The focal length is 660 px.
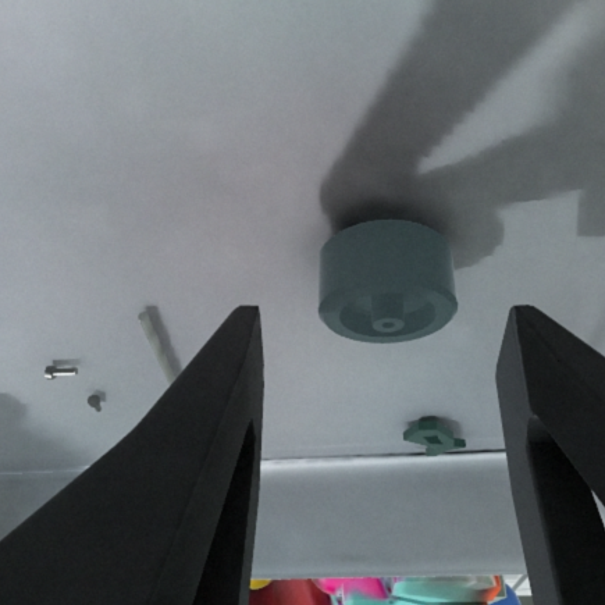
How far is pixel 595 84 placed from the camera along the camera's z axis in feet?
0.242

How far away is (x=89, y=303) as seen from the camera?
0.404 ft

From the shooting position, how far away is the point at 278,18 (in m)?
0.067

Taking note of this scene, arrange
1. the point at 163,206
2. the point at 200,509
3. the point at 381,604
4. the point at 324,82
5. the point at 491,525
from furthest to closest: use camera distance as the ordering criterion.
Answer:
1. the point at 381,604
2. the point at 491,525
3. the point at 163,206
4. the point at 324,82
5. the point at 200,509

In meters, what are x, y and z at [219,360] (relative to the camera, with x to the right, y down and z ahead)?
(-0.009, 0.006, 0.071)

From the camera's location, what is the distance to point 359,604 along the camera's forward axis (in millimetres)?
261

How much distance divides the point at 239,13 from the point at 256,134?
1.8cm

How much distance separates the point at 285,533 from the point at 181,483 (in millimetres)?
175

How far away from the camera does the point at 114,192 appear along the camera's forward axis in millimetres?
93

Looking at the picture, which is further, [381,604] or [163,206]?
[381,604]

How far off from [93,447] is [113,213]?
128 mm

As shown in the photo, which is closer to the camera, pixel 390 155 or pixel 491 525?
pixel 390 155

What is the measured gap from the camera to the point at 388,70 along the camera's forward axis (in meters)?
0.073

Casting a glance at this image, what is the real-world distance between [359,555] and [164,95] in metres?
0.173

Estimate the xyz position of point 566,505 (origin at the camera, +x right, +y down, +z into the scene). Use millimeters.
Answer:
(32, 24, 79)

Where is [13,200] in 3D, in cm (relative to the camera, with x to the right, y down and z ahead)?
(-4.2, -1.5, 9.5)

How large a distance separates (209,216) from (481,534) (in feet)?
0.499

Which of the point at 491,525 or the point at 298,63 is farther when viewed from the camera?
the point at 491,525

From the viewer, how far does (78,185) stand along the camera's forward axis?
0.092 meters

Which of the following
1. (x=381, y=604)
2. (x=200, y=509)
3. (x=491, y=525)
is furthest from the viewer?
(x=381, y=604)

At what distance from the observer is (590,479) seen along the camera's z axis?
65mm

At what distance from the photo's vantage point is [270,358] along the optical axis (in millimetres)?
145

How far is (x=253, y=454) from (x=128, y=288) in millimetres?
48
